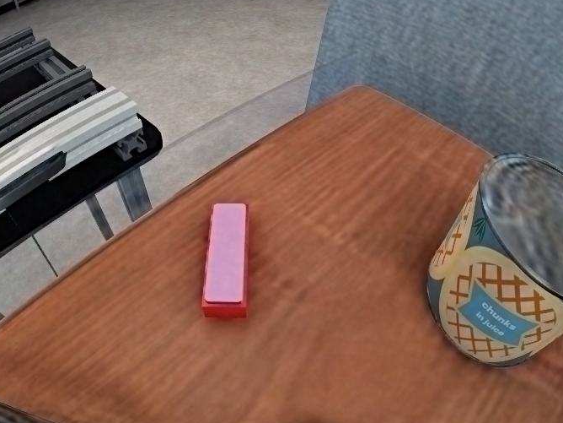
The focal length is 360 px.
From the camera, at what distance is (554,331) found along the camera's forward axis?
9.2 cm

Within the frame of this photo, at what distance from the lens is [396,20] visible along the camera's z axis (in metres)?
0.243

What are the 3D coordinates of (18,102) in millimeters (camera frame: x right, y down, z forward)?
(-204, -87, 223)

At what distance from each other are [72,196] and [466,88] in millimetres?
284

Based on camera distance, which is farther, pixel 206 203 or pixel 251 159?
pixel 251 159

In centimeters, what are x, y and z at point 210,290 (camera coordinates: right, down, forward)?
(-2.5, 2.7, 12.4)

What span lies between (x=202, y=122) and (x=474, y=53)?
121.5 cm

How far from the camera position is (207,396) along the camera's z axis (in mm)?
110

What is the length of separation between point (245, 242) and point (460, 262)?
0.262ft

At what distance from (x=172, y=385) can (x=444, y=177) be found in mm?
168

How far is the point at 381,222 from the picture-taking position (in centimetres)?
16.4

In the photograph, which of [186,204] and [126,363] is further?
[186,204]

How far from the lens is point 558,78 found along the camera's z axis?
187 millimetres

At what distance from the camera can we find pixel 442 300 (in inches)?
4.96

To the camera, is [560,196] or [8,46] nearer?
[560,196]

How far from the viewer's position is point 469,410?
0.107 m

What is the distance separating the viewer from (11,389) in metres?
0.100

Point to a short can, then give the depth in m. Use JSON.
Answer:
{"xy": [490, 278], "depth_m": 0.099}
